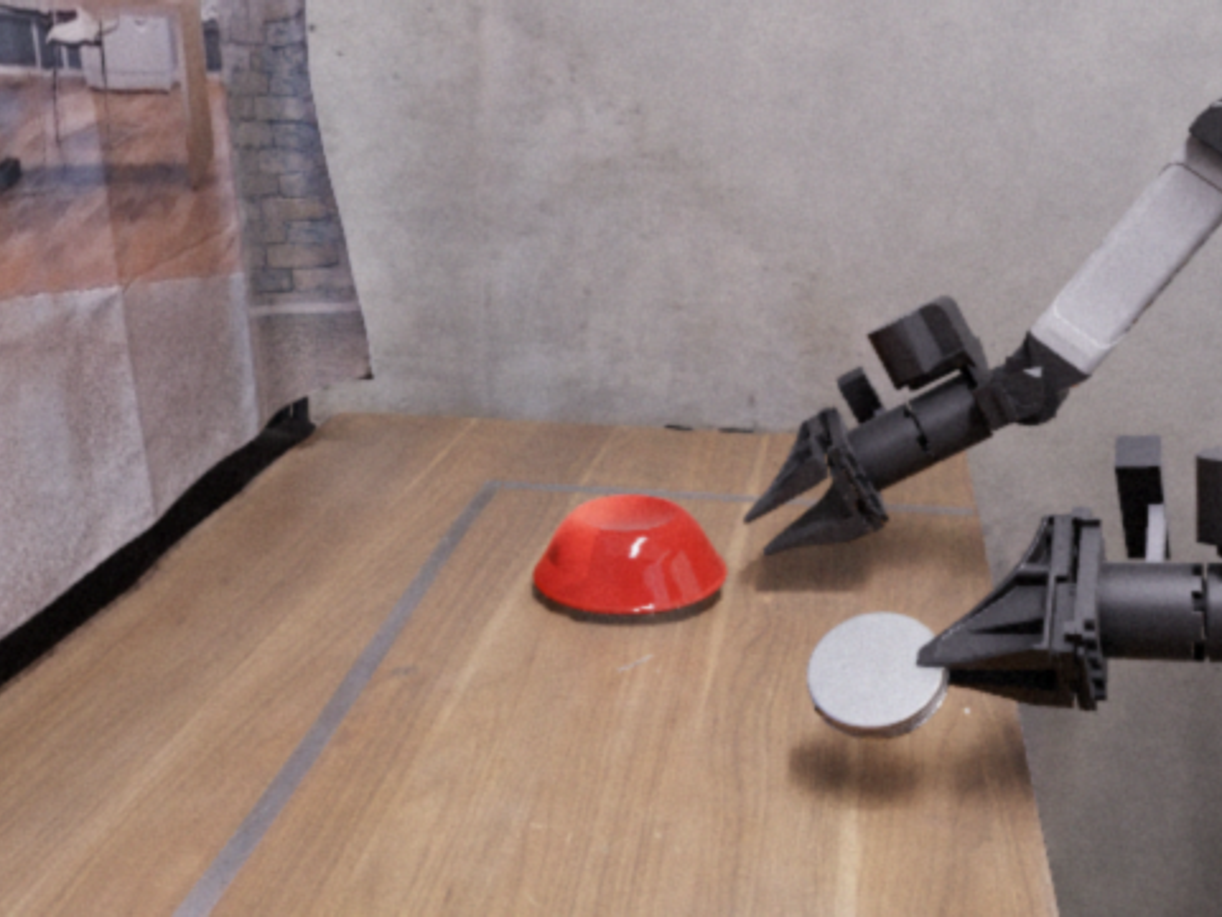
Query: What does the red bowl measure across? Give it in cm. Tell me briefly.
Result: 14.6 cm
Query: If you measured from the camera, would the silver jar lid or the red bowl be closer? Tell me briefly.
Result: the silver jar lid
